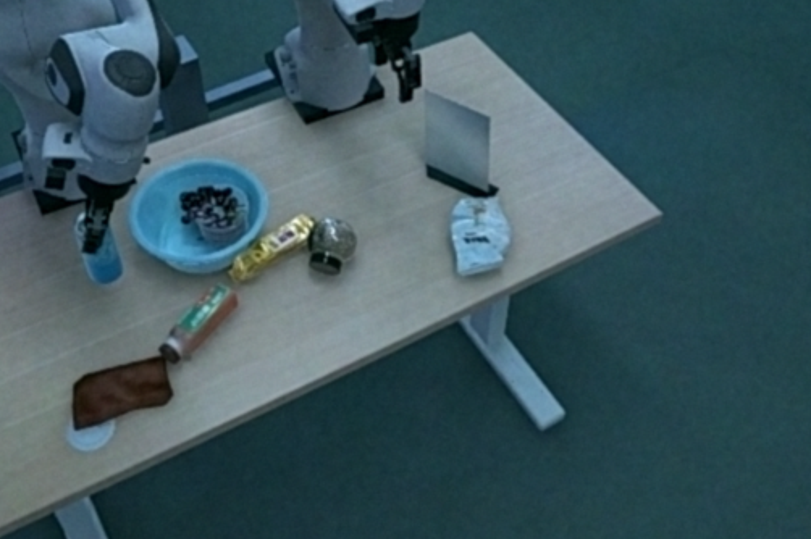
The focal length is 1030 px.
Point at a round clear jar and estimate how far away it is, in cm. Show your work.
Pixel: (341, 233)
Opposite edges: (308, 233), (356, 245)
Size in pixels = sqrt((356 - 308)**2 + (245 - 233)**2) = 49 px
Physical size ~ 8.2 cm
Distance from the camera = focal length * physical size / size in pixels = 1030 * 8.2 / 49 = 172.4 cm
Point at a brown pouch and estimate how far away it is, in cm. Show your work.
Pixel: (138, 383)
Opposite edges: (71, 405), (167, 379)
Size in pixels = sqrt((167 - 71)**2 + (405 - 379)**2) = 99 px
Physical size ~ 14.4 cm
Distance from the camera = focal length * physical size / size in pixels = 1030 * 14.4 / 99 = 149.8 cm
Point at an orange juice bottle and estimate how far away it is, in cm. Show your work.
Pixel: (201, 328)
Opposite edges: (176, 346), (232, 290)
Size in pixels = sqrt((232 - 176)**2 + (346 - 290)**2) = 79 px
Physical size ~ 12.5 cm
Distance from the camera = focal length * physical size / size in pixels = 1030 * 12.5 / 79 = 163.0 cm
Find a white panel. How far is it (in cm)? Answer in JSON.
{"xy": [459, 162], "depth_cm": 183.8}
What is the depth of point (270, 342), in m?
1.64
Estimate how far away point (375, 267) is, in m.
1.74
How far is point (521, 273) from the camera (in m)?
1.74
